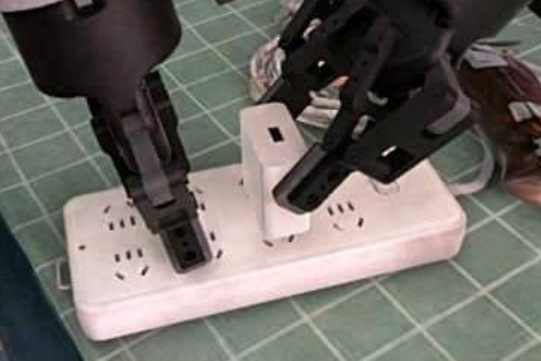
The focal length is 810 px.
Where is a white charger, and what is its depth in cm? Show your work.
Location: (271, 148)
Edges: (271, 102), (279, 237)
Span in the image = √((279 - 271)² + (237 - 102)²) = 135 px
True span ≈ 7.1 cm
Distance = focal length · true span / span in the image = 810 · 7.1 / 135 = 42.6 cm
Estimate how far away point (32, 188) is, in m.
0.545
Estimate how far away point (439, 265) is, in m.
0.476
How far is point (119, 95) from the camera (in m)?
0.355
